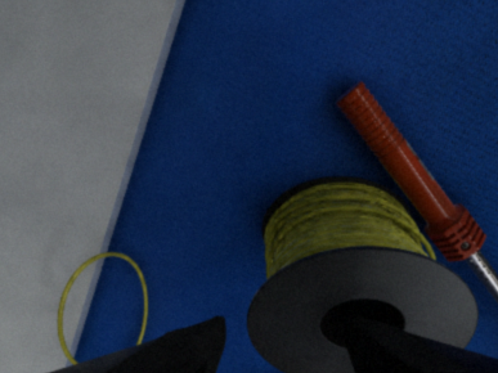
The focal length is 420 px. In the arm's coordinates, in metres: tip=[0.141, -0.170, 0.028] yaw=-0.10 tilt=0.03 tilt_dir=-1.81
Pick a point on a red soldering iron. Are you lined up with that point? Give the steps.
Red soldering iron: pixel (436, 211)
Where the gripper would land: (284, 317)
Offset right in the picture ~ 0.082 m
Offset up in the picture ~ 0.013 m
Picture right, in the arm's axes = (cos(yaw), sin(yaw)) = (cos(-0.10), sin(-0.10)) = (0.995, -0.100)
Picture up, in the arm's axes = (-sin(yaw), cos(yaw)) = (0.100, 0.995)
Move = offset right * picture right + offset up * picture up = 0.082 * (0.995, -0.100) + 0.013 * (0.100, 0.995) = (0.083, 0.005) m
Goal = tip + move = (0.141, -0.170) + (0.083, 0.005) = (0.224, -0.165) m
Length of the move = sqrt(0.083**2 + 0.005**2) = 0.083 m
Lined up (within 0.02 m)? 0.083 >= 0.02, so no
